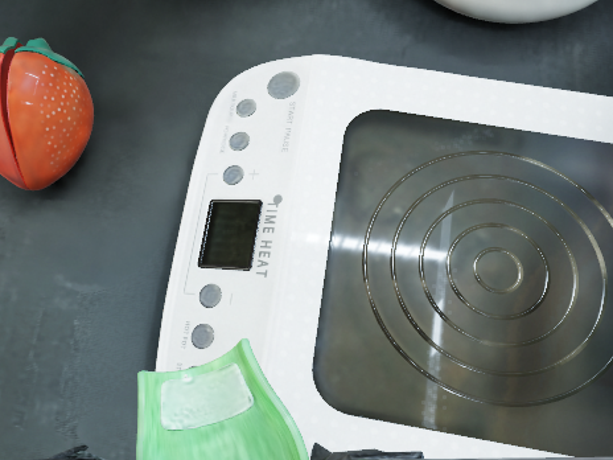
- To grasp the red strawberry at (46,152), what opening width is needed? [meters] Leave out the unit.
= 0.033
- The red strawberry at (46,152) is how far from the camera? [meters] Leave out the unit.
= 0.207
